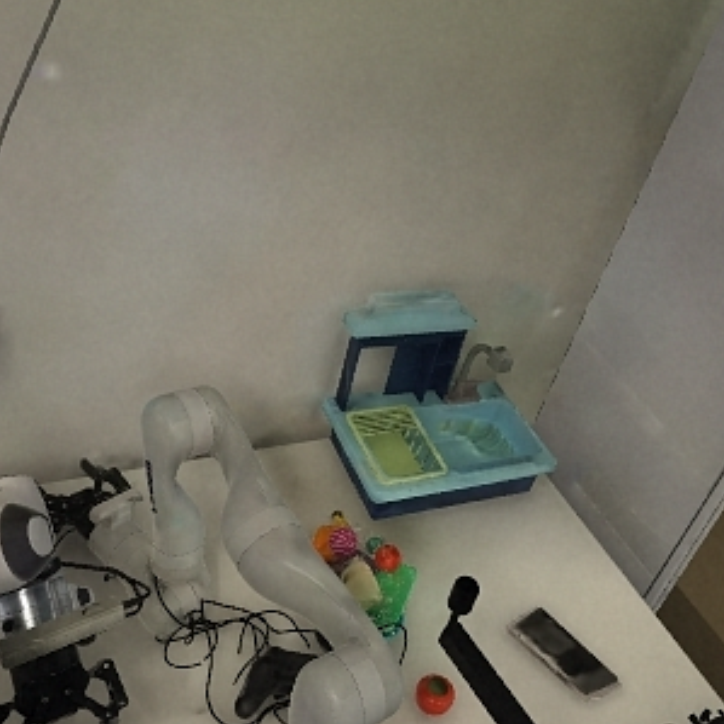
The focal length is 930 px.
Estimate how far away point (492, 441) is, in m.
1.930
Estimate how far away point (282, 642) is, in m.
1.412
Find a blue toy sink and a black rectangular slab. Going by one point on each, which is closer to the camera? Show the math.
Blue toy sink: pixel (424, 337), depth ≈ 171.8 cm
Black rectangular slab: pixel (533, 625), depth ≈ 154.6 cm
Compare the depths: 154.6 < 171.8
Answer: black rectangular slab
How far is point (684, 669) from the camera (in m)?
1.580
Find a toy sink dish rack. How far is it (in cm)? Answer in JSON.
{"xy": [398, 449], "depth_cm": 176.4}
